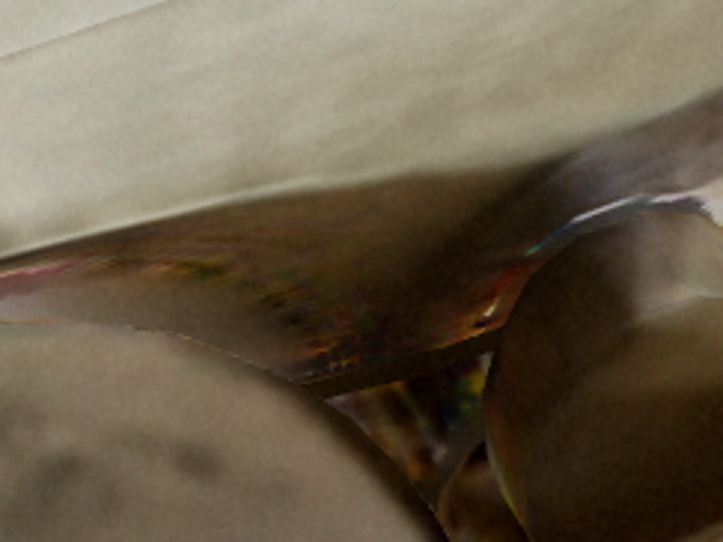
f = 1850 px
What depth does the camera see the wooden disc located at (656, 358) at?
about 175 mm
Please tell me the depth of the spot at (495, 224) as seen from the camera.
about 175 mm
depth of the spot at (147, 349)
about 137 mm
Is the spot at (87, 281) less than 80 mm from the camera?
no
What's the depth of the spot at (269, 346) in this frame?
about 189 mm
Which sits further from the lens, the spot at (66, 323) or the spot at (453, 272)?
the spot at (453, 272)
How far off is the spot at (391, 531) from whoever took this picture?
about 139 mm
